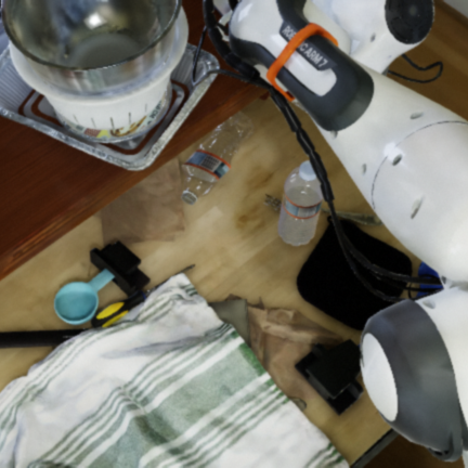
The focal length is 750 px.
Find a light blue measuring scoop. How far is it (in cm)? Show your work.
Position in the image: (118, 270)
Edges: (54, 305), (138, 257)
Size in pixels = √((138 − 54)² + (305 − 257)²) = 97 px
Physical size ≈ 15.8 cm
Distance = focal length × physical size / size in pixels = 750 × 15.8 / 97 = 122.2 cm
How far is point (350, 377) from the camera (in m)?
1.130
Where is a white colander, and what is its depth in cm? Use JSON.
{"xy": [133, 105], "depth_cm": 111.4}
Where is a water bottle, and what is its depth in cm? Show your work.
Position in the image: (303, 204)
Edges: (281, 203), (320, 209)
Size in pixels = √((320 − 281)² + (209 − 203)²) = 39 px
Physical size ≈ 6.2 cm
Distance = focal length × physical size / size in pixels = 750 × 6.2 / 39 = 119.2 cm
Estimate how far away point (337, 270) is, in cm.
125.2
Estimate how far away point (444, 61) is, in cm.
263.7
